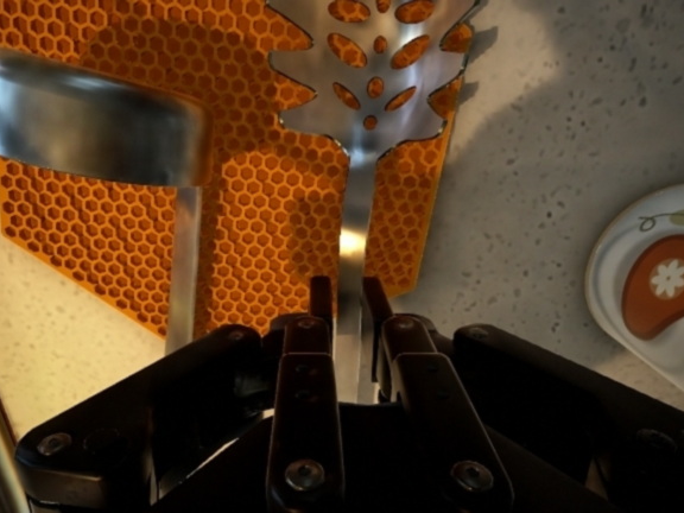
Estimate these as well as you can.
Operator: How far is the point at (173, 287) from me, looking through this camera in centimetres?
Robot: Somewhere near 18.1 cm.
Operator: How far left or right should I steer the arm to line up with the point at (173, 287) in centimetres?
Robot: Approximately 6.8 cm left.
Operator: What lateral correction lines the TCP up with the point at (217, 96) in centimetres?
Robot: About 4.7 cm left, I think.
